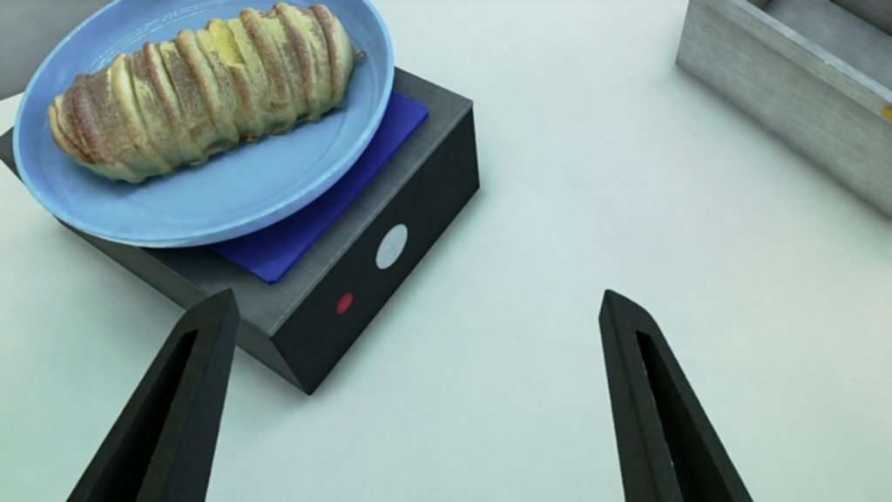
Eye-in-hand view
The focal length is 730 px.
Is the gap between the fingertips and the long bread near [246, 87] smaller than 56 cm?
Yes

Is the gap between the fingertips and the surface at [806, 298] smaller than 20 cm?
No

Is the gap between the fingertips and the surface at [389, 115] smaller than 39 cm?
Yes

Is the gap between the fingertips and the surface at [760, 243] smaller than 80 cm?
Yes

